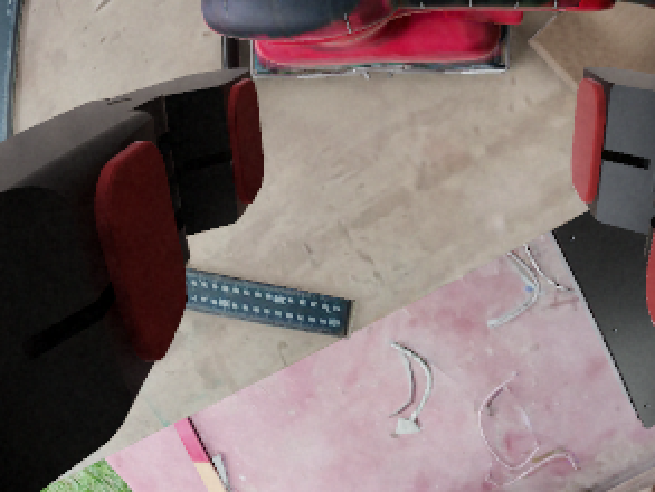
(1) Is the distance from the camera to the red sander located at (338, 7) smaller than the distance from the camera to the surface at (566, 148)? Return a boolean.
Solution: true
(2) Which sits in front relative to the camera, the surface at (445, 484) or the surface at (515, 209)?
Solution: the surface at (515, 209)
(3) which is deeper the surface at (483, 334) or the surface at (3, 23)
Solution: the surface at (483, 334)
